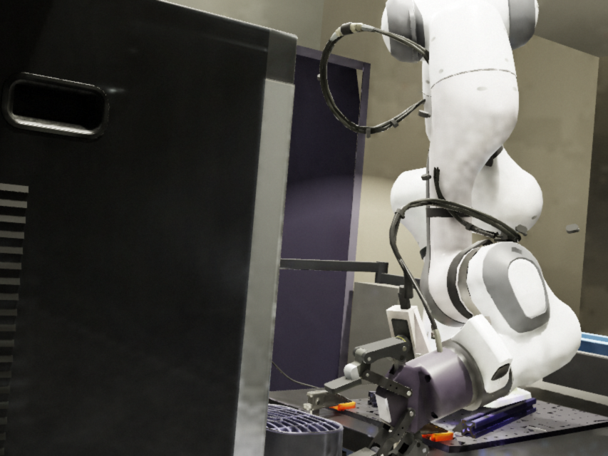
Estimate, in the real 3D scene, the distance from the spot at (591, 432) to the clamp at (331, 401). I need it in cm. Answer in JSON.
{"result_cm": 44.9}
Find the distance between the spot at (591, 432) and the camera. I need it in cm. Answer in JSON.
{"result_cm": 128.3}
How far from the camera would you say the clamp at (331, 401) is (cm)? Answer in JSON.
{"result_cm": 125.7}
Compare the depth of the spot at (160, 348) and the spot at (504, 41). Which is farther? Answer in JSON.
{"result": "spot at (504, 41)"}
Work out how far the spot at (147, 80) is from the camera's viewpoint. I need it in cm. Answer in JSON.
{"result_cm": 60.9}
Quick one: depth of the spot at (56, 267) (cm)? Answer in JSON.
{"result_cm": 57.4}
